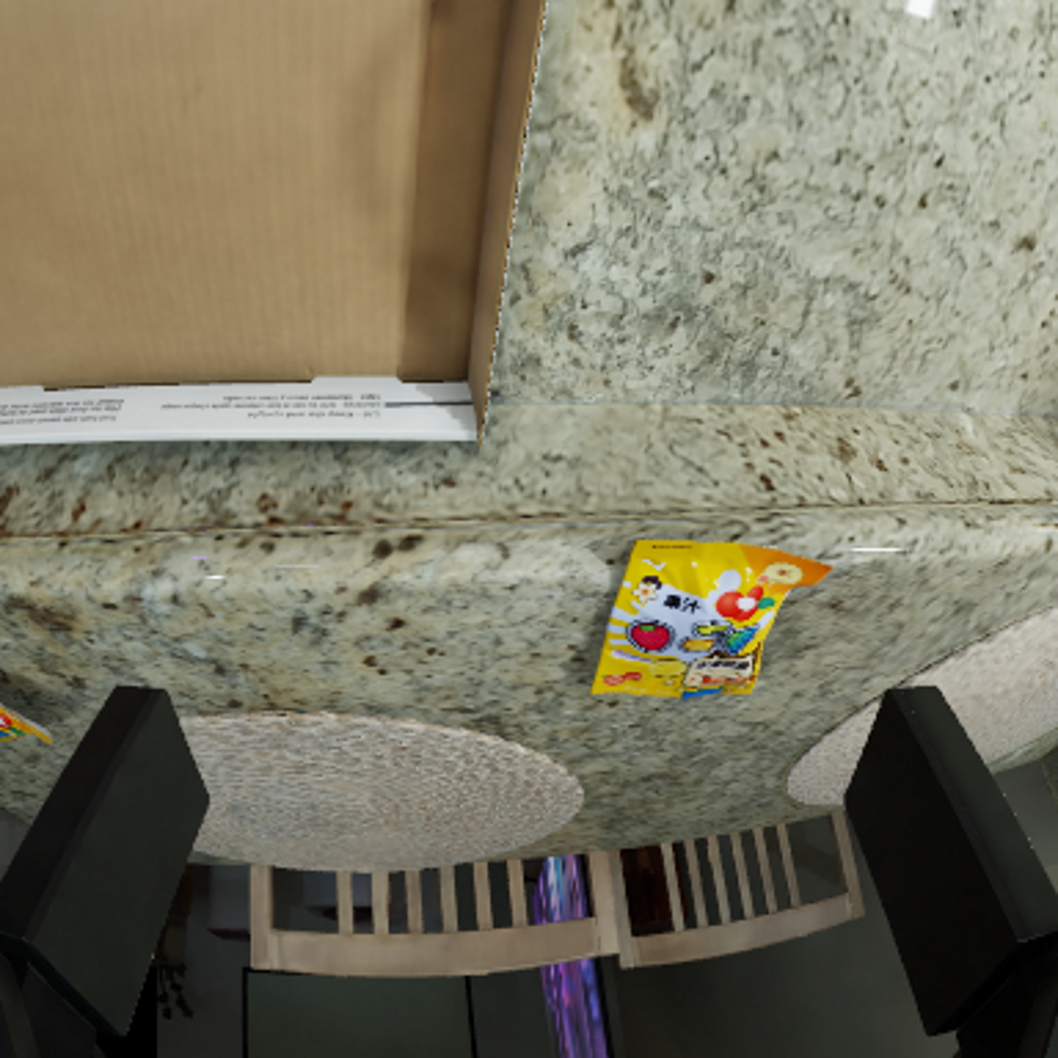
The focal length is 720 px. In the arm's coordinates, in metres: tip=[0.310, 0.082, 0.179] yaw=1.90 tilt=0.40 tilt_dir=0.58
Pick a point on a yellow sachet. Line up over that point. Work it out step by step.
Yellow sachet: pixel (701, 624)
Going straight down, the gripper lands at: (465, 112)
Offset right in the picture ~ 0.085 m
Offset up in the picture ~ -0.172 m
Picture right, in the arm's axes = (cos(yaw), sin(yaw)) = (cos(1.90), sin(1.90)) = (-0.323, 0.946)
Picture up, in the arm's axes = (-sin(yaw), cos(yaw)) = (-0.946, -0.323)
Move = offset right * picture right + offset up * picture up = 0.085 * (-0.323, 0.946) + (-0.172) * (-0.946, -0.323) = (0.135, 0.136) m
Target = tip + move = (0.310, 0.082) + (0.135, 0.136) = (0.445, 0.218) m
Distance to move = sqrt(0.135**2 + 0.136**2) = 0.192 m
Lined up before moving (within 0.02 m)? 0.192 >= 0.02, so no
